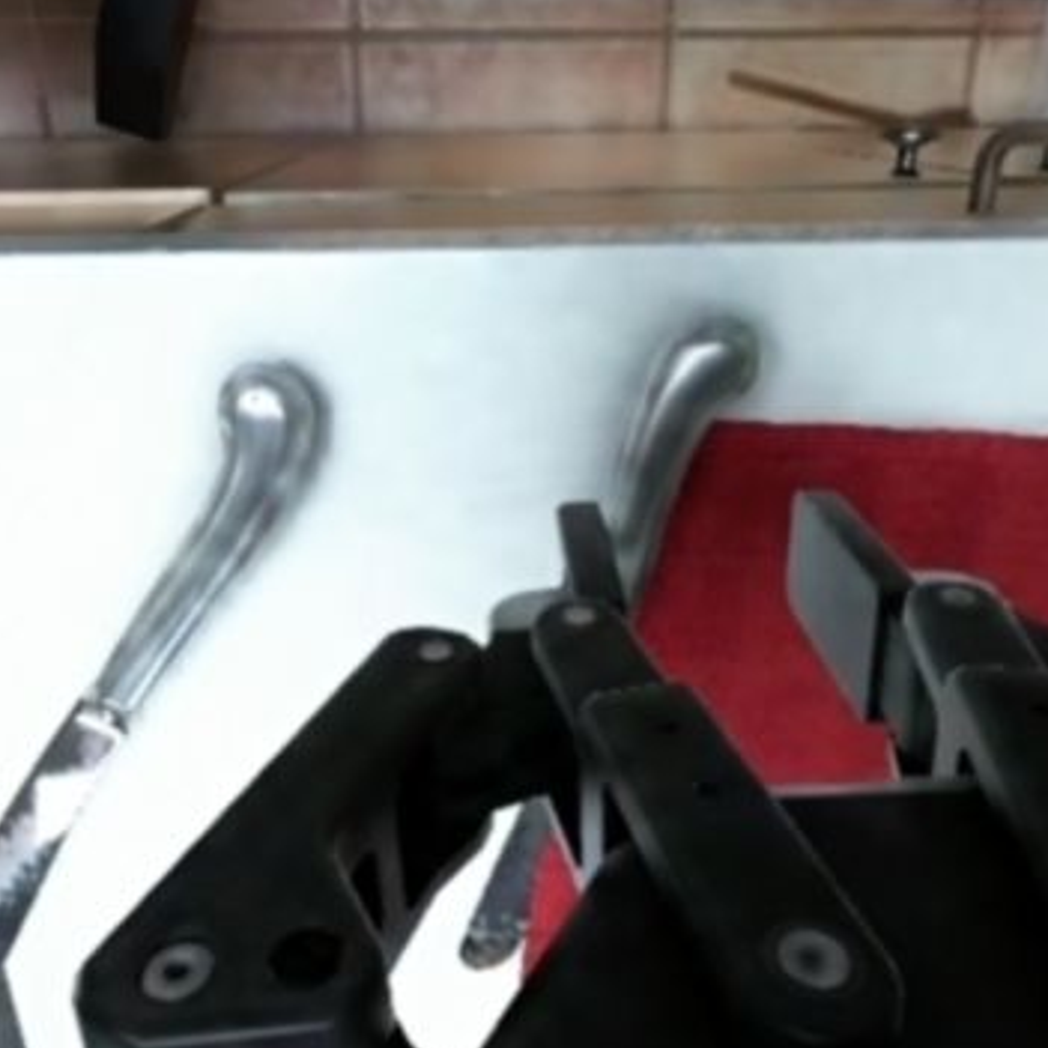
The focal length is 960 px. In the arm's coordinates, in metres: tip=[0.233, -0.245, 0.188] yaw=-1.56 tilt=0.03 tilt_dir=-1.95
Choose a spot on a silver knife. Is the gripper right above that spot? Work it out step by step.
Silver knife: pixel (658, 410)
Spot straight below the gripper: (610, 392)
Offset right in the picture ≈ 0.009 m
Offset up in the picture ≈ -0.001 m
Picture right, in the arm's axes = (cos(yaw), sin(yaw)) = (cos(-1.56), sin(-1.56)) = (0.011, -1.000)
Picture up, in the arm's axes = (-sin(yaw), cos(yaw)) = (1.000, 0.011)
Move = offset right × picture right + offset up × picture up = 0.009 × (0.011, -1.000) + (-0.001) × (1.000, 0.011) = (-0.001, -0.009) m
New position = tip + move = (0.233, -0.245) + (-0.001, -0.009) = (0.232, -0.254) m
Length of the move = √((-0.001)² + (-0.009)²) = 0.009 m
Lined up (within 0.02 m)? 0.009 < 0.02, so yes
